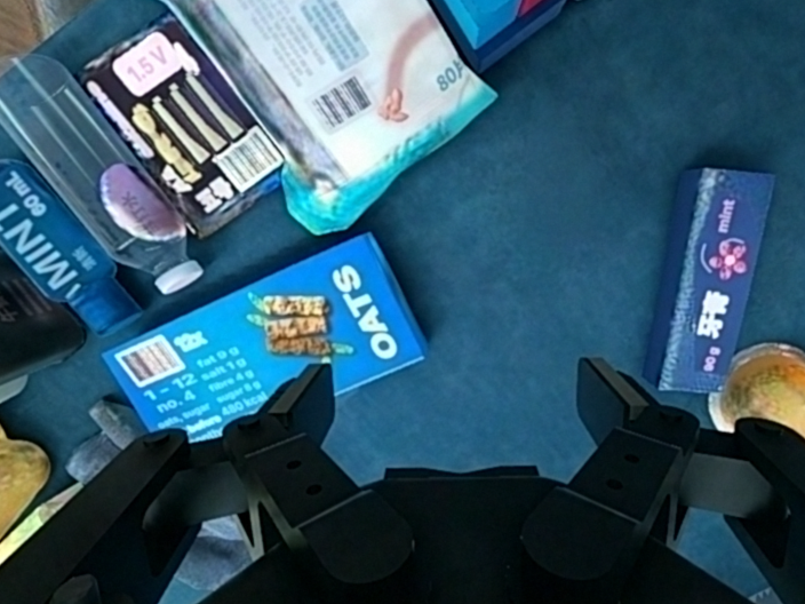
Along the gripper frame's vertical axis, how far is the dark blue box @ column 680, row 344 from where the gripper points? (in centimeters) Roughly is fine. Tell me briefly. The gripper should go 4 cm down.
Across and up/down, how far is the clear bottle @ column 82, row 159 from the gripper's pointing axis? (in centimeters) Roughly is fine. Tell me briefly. Go 24 cm to the left and 9 cm up.
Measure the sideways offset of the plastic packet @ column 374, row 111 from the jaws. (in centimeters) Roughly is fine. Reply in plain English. Roughly 5 cm to the left for the plastic packet @ column 374, row 111.
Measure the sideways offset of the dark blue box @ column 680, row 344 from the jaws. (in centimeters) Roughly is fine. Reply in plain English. Roughly 17 cm to the right for the dark blue box @ column 680, row 344.
